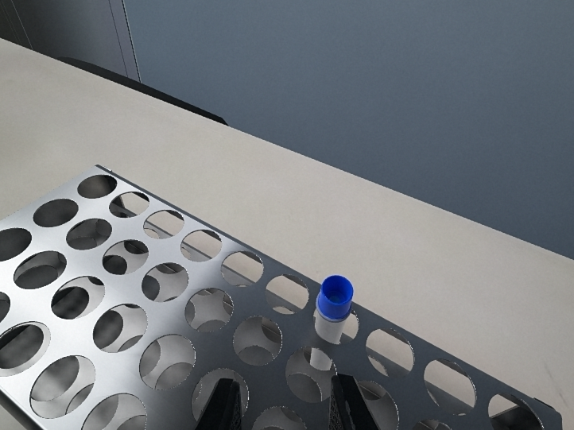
From the fingertips, the distance to the blue capped tube at (x=329, y=331) comes to 0.044 m.
Counting only the direction the gripper points, the point at (x=70, y=328) is ahead of the jaw tips by 0.041 m.
The gripper's remaining advance to be level with the point at (x=180, y=392) is 0.024 m.
The gripper's remaining advance to be level with the point at (x=87, y=403) is 0.018 m.
Aligning the TCP with the point at (x=70, y=328) requires a shift to the left.
The side of the gripper that the point at (x=87, y=403) is on is the left.
The off-center distance of the point at (x=180, y=392) from the gripper centerline is 0.041 m to the left.
